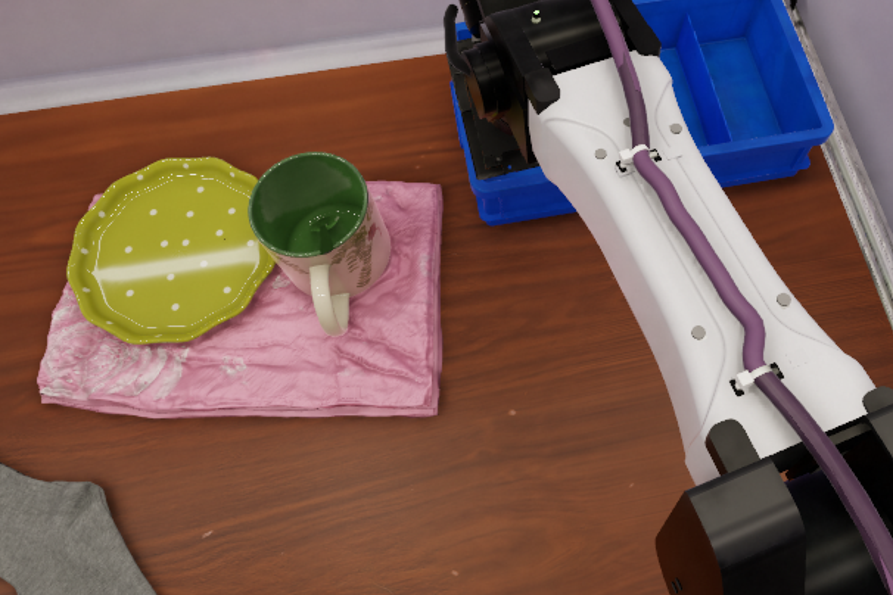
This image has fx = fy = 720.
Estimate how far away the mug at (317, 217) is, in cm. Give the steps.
Actual span ≈ 14.2 cm
Opposite edges: (277, 162), (368, 288)
Apparent span = √((368 − 277)² + (288 − 162)²) = 155 px
Distance = focal length × actual span / apparent span = 720 × 14.2 / 155 = 66.0 cm
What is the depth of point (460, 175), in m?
0.760
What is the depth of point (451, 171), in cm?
76.2
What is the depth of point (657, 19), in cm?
77.4
